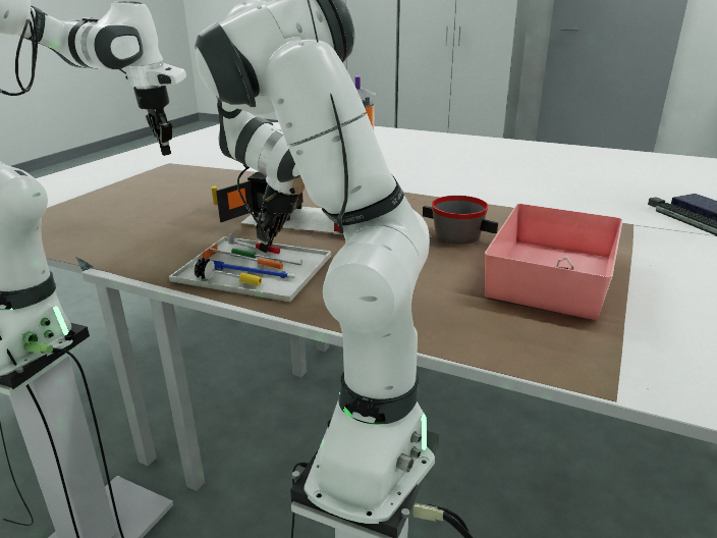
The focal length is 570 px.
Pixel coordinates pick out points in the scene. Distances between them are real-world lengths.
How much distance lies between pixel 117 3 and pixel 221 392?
133.9cm

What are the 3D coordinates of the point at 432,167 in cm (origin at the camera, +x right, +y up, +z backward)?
(25.9, 35.6, -201.6)

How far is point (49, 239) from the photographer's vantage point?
4.839 ft

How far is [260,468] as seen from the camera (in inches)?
69.36

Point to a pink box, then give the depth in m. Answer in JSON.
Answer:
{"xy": [512, 272], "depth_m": 1.124}

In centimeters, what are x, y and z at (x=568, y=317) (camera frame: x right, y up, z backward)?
(40.6, -9.4, -111.1)

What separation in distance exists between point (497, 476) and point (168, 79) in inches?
56.18

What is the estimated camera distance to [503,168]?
1997mm

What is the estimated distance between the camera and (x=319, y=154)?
697mm

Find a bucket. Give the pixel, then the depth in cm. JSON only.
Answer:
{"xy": [459, 215], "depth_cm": 137.5}

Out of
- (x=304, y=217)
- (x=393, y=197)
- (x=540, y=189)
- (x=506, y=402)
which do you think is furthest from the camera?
(x=506, y=402)

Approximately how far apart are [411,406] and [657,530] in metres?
1.13

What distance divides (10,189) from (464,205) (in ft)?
3.35

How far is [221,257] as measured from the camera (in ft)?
4.46

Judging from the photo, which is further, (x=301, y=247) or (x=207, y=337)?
(x=207, y=337)

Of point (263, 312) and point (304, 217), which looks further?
point (304, 217)

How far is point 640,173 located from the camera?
6.334 feet

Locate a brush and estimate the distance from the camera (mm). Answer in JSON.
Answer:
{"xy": [201, 269], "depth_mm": 1241}

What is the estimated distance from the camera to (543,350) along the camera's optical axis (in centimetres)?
101.3

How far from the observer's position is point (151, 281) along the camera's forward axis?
1.26m
